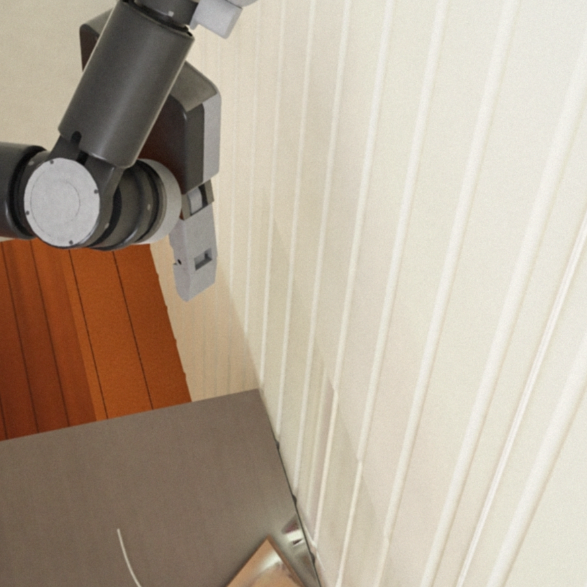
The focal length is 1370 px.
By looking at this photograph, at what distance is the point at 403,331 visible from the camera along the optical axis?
110.6 centimetres

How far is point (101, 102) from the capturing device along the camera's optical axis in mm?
1037

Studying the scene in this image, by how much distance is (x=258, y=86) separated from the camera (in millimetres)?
1498

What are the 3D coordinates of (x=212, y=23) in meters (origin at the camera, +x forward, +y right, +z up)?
(1.025, -0.060, 0.201)

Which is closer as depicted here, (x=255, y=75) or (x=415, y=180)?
(x=415, y=180)

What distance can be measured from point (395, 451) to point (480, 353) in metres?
0.293

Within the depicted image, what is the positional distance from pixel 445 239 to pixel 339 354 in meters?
0.407

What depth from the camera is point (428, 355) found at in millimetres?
1057

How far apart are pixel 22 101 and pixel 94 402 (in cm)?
58.7

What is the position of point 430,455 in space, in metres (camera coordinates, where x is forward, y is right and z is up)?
(1.097, 0.110, -0.130)

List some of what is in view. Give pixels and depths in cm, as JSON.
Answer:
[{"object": "wooden board", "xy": [269, 539], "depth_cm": 168.5}]

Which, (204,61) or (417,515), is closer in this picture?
(417,515)

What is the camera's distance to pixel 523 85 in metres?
0.771

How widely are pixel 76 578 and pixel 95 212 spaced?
71.6cm

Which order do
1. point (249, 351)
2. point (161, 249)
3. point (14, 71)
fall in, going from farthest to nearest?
point (161, 249) → point (14, 71) → point (249, 351)

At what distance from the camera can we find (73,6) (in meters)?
2.423

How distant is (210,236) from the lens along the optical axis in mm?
1298

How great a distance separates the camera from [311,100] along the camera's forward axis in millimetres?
1262
